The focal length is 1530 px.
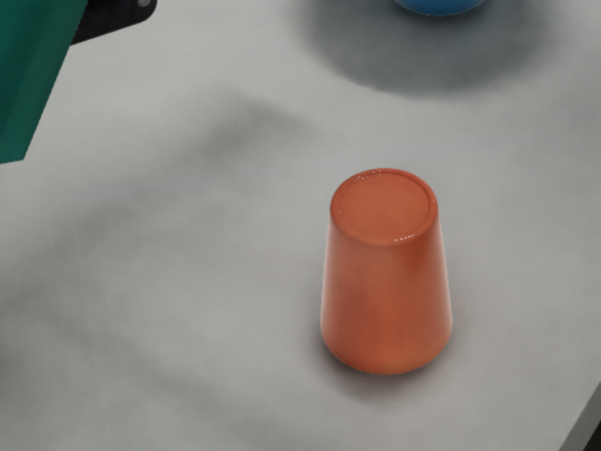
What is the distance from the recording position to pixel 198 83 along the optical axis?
21.89 inches

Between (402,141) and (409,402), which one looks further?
(402,141)

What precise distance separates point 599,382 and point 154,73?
204mm

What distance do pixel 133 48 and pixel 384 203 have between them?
17.0 cm

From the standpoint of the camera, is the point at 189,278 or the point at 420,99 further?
the point at 420,99

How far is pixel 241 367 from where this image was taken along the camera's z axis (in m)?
0.467

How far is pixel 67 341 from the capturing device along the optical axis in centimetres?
47.8

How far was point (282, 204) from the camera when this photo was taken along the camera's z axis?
51.2cm

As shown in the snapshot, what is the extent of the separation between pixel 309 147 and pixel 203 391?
10.8cm

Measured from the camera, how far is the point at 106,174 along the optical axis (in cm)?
52.7

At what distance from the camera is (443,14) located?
57.2 centimetres

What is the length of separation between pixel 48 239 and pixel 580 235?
174mm

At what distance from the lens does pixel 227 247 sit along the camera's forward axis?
501mm

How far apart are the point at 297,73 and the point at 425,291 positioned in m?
0.141

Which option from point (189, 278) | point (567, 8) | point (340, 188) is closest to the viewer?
point (340, 188)

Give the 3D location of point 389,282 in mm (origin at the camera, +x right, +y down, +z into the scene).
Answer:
(25, 16, 435)

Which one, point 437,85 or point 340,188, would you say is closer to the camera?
point 340,188

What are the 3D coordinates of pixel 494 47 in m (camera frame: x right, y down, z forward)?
(0.071, -0.065, 0.561)

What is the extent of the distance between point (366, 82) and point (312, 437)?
15.5 cm

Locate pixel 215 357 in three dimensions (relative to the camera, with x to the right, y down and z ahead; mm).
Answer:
(-26, 40, 470)

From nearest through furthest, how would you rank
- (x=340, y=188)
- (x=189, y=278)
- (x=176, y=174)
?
(x=340, y=188) → (x=189, y=278) → (x=176, y=174)

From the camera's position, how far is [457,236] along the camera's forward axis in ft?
1.636

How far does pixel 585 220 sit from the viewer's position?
1.642 feet
